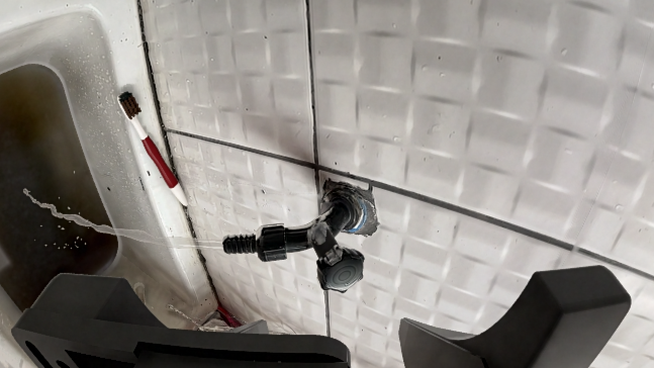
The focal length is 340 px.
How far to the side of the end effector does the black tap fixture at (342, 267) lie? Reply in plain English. It's 0.5 cm right.
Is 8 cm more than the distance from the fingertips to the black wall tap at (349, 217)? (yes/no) No.
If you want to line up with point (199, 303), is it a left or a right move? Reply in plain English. Left, no doubt.
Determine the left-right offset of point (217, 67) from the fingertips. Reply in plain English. 10.1 cm left, more or less.
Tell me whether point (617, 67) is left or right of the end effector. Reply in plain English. Right, as far as I can tell.
